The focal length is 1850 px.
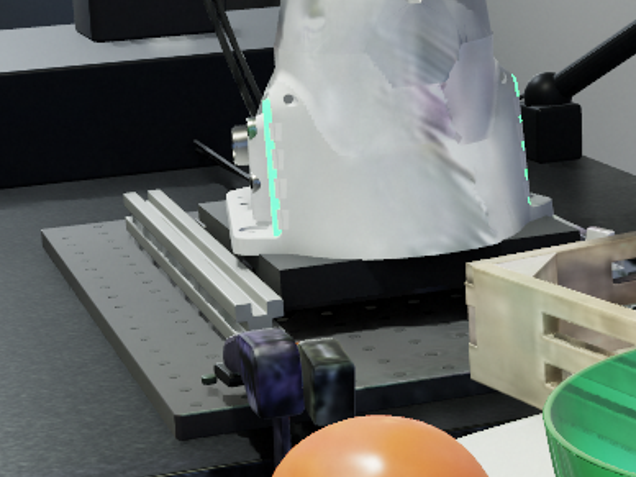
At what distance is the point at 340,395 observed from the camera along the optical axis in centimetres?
80.6

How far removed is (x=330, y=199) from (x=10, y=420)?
0.204m

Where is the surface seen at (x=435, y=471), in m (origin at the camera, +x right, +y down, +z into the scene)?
(0.032, 0.064, 0.507)

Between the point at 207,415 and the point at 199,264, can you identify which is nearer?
the point at 207,415

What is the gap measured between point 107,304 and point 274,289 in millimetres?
138

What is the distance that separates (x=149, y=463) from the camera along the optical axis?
2.749ft

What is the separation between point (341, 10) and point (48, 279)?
341 mm

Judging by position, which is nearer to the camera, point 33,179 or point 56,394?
point 56,394

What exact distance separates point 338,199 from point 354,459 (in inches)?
18.80

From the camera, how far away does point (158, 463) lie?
0.837 m

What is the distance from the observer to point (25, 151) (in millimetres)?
1525

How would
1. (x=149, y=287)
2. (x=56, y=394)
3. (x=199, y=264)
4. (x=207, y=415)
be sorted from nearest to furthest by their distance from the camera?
(x=207, y=415) < (x=56, y=394) < (x=199, y=264) < (x=149, y=287)

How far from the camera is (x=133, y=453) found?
0.853 meters

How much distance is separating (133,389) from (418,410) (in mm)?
158

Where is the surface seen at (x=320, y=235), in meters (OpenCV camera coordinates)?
(0.001, -0.002, 0.983)

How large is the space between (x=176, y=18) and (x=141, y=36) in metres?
0.036

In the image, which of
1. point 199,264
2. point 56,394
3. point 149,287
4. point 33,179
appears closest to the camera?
point 56,394

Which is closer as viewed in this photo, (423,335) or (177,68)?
(423,335)

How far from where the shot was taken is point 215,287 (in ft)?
3.219

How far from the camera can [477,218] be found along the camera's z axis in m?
0.983

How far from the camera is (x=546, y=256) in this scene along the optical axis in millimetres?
783

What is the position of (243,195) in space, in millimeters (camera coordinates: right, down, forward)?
(-45, -26, 1128)

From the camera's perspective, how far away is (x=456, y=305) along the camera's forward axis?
40.23 inches
